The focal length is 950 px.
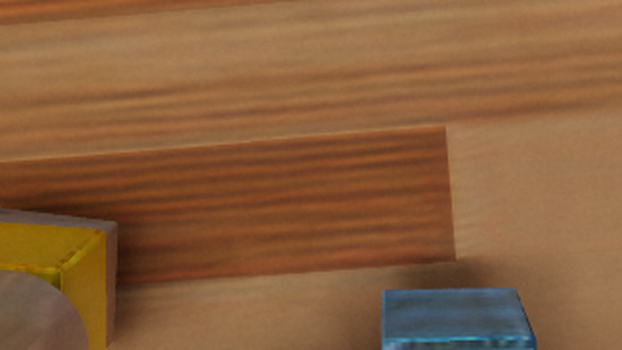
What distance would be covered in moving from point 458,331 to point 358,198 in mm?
52

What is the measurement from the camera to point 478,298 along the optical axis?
0.622 ft

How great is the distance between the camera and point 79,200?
225 mm

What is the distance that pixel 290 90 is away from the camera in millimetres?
214

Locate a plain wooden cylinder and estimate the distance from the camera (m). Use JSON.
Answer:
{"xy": [22, 347], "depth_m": 0.159}

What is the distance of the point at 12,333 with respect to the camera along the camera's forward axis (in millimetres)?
160

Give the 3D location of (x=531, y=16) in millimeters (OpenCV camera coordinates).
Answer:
(48, -34, 204)

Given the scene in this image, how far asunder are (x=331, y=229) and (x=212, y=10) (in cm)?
5.5

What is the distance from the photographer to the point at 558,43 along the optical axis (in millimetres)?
204

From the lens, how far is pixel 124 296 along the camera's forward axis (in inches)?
8.99

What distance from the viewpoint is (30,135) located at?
0.224 meters

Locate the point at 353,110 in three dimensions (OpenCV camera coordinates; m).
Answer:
(0.009, -0.014, 0.213)

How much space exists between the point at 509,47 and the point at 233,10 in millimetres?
60

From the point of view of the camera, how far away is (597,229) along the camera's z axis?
210mm

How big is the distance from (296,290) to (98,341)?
1.76 inches

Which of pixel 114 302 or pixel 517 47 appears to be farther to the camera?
pixel 114 302
